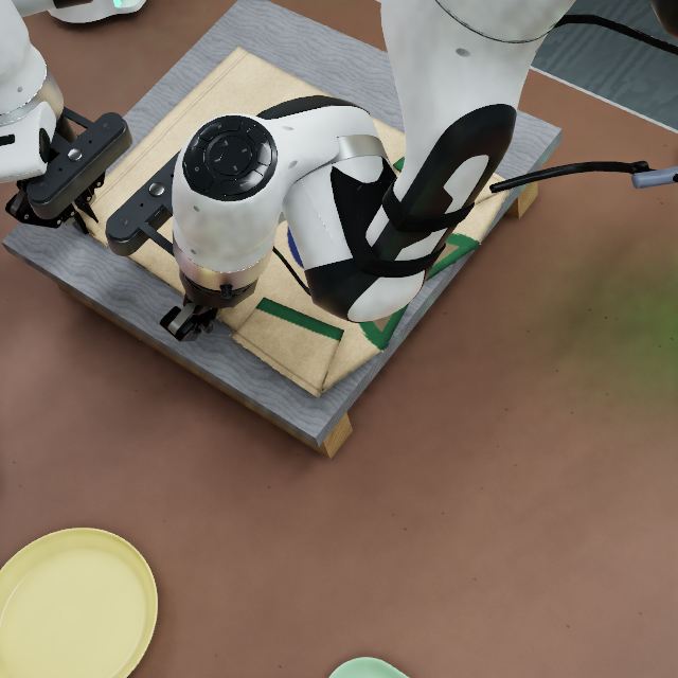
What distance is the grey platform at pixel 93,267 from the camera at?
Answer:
1.30 m
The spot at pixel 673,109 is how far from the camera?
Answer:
2.38 m
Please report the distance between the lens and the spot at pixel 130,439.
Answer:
1.31 m
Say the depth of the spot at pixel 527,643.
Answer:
1.13 m
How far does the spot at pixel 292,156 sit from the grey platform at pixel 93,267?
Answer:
0.46 m
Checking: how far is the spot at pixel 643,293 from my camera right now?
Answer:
1.30 m
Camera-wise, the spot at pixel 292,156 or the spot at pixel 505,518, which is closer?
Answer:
the spot at pixel 292,156
